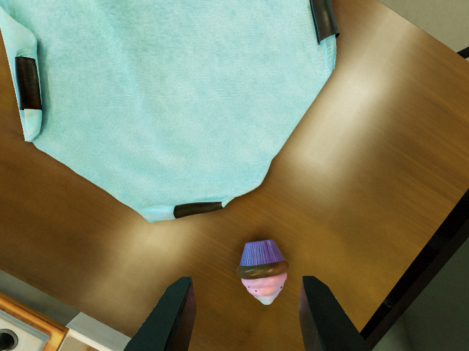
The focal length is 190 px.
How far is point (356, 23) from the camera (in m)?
0.180
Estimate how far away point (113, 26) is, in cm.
17.2
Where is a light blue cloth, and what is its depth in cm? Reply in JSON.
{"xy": [178, 74], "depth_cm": 18.2}
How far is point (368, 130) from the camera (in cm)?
19.1
